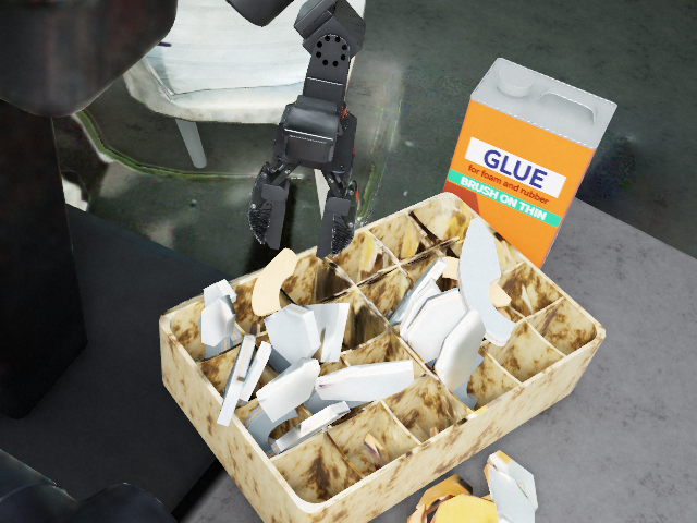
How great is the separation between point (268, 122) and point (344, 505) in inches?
26.58

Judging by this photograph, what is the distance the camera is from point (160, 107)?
126.9 centimetres

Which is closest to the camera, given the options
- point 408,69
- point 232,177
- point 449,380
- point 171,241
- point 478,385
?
point 449,380

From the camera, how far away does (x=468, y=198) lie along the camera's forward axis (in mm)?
1173

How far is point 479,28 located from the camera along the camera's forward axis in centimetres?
229.2

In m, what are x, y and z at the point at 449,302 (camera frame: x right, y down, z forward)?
(0.110, 0.045, 0.911)

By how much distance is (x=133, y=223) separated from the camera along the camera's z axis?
1649 millimetres

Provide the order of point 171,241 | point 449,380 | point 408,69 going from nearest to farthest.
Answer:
point 449,380, point 171,241, point 408,69

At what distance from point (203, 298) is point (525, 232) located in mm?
470

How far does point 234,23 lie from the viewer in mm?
1392

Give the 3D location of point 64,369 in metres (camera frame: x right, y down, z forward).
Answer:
(-0.375, 0.143, 1.102)

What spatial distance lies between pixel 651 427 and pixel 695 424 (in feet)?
0.20

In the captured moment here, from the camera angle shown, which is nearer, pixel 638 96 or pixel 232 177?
pixel 232 177

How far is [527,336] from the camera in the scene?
3.316ft

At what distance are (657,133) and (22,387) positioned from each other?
165.1cm

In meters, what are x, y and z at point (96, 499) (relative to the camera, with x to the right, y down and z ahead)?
(-0.128, 0.121, 0.425)

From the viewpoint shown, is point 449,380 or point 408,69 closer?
point 449,380

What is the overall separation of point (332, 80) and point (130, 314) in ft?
1.80

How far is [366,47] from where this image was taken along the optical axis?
2160mm

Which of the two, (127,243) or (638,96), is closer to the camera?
(127,243)

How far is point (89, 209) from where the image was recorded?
65.27 inches

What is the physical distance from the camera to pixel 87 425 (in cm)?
105.9

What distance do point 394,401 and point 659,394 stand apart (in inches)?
15.80
